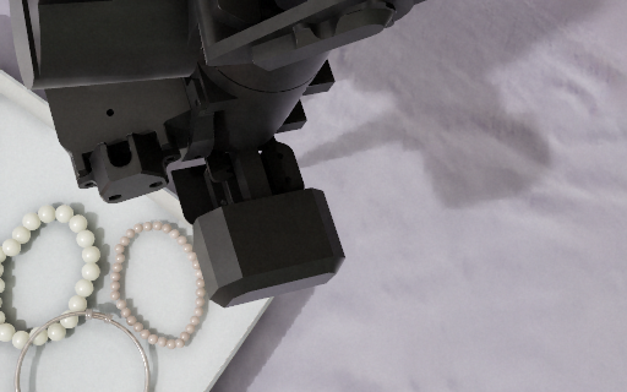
**Question:** Give me the range from the camera to the thin metal bangle near (x=88, y=312). (Unit: cm)
**Answer:** 66.0

**Question:** Give me the range from the camera to the small bead bracelet near (x=198, y=300). (Unit: cm)
**Answer:** 67.7

**Question:** Give me the range from the camera to the spot at pixel (x=423, y=194). (Unit: cm)
**Answer:** 71.7

**Question:** Give me the range from the camera to the spot at pixel (x=445, y=226). (Unit: cm)
**Answer:** 71.4

**Question:** Give me the range from the camera to the spot at pixel (x=409, y=373). (Unit: cm)
**Answer:** 69.0

**Question:** Give me the range from the camera to the white bead bracelet near (x=43, y=213). (Unit: cm)
**Answer:** 67.4

